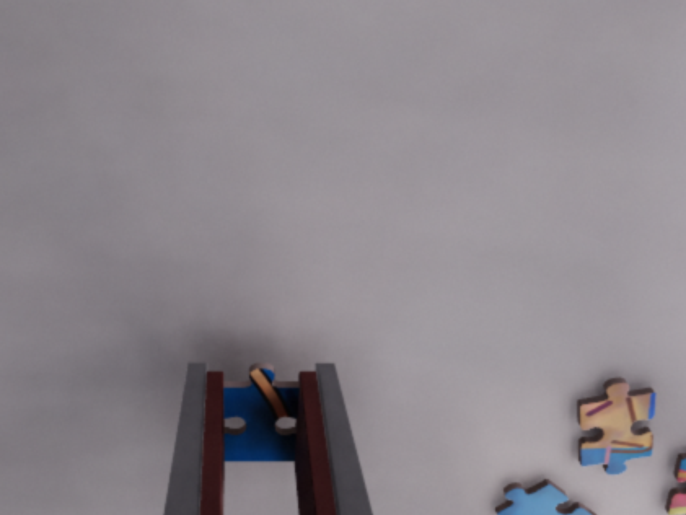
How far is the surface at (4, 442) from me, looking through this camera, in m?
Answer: ~0.14 meters.
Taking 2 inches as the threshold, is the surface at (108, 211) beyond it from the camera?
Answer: Yes.
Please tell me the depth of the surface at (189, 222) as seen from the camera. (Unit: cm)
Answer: ~12 centimeters.
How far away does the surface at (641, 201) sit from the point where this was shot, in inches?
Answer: ~5 inches.
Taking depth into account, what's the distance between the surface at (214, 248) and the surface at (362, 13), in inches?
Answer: ~2 inches.
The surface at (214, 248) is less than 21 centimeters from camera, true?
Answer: Yes.
